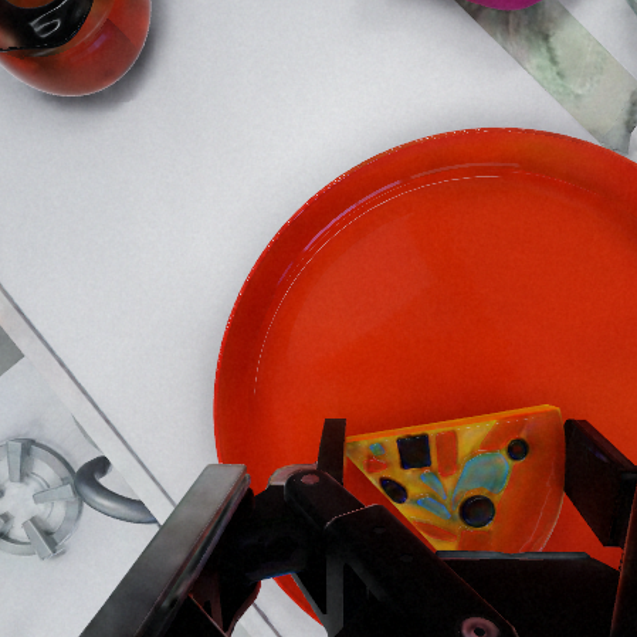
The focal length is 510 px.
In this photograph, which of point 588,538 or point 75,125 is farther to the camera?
point 75,125

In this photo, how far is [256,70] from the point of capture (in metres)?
0.20

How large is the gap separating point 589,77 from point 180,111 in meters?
0.14

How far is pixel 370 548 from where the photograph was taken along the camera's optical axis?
3.23 inches

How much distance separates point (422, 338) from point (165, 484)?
0.366 ft

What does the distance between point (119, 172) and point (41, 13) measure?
0.05 m

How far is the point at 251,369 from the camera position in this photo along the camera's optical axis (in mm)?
187

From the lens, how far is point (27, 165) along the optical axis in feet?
0.68

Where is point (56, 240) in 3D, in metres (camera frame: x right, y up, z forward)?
(-0.096, 0.026, 0.203)

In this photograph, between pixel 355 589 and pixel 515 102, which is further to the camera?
pixel 515 102

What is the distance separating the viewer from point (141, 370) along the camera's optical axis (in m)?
0.20

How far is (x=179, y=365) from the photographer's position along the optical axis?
196 millimetres

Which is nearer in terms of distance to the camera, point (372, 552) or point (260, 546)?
point (372, 552)

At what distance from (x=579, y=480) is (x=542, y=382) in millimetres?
47

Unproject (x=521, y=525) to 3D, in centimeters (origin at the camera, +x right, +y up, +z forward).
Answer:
(6.2, -6.4, 14.6)

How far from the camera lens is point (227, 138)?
20.0 centimetres

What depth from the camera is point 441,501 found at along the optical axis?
0.15 m

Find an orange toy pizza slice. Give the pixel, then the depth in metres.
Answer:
(493, 493), 0.148 metres
